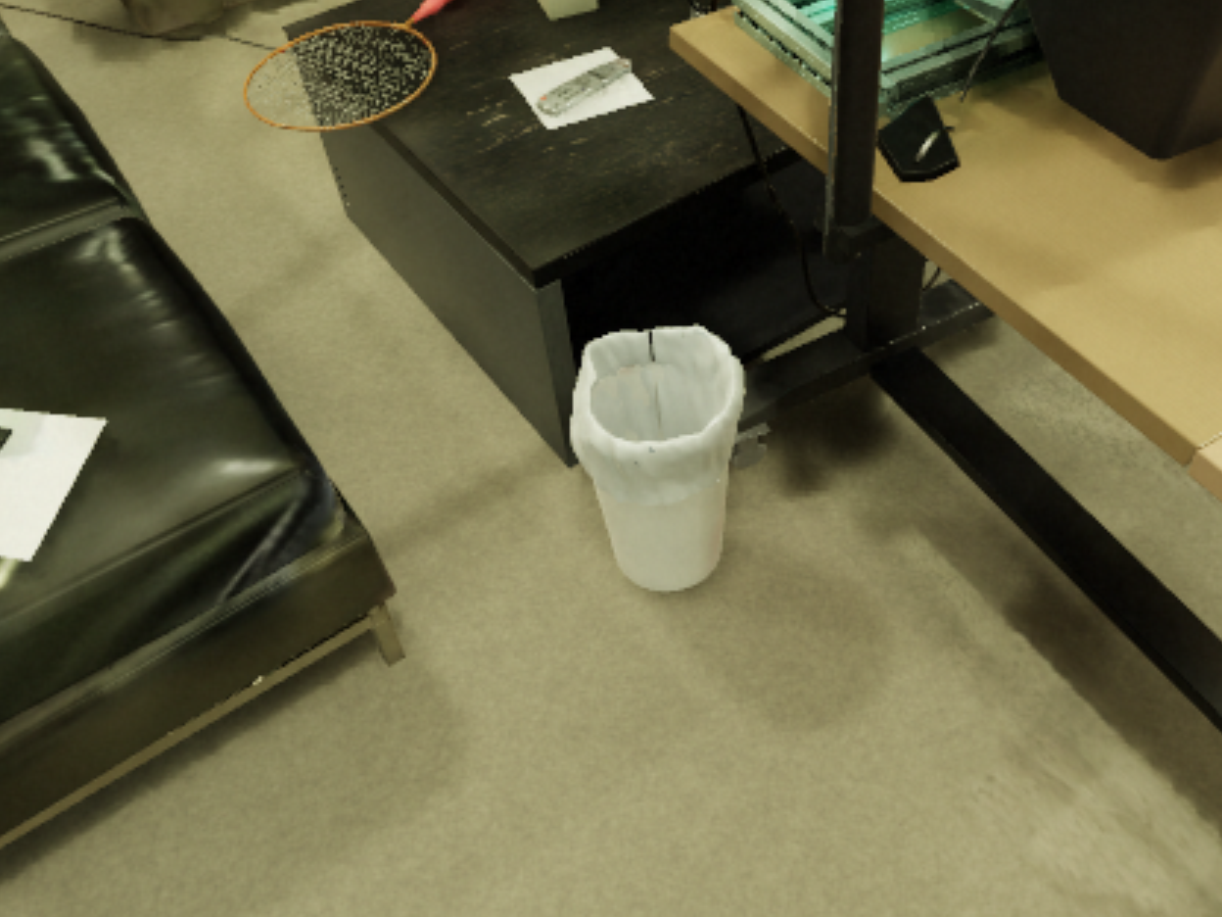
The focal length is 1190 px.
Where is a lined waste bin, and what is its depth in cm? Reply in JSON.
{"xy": [635, 451], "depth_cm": 136.3}
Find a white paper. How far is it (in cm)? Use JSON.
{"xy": [612, 101], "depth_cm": 175.7}
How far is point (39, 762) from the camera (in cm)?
127.3
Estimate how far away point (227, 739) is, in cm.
151.9
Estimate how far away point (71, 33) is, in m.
2.753
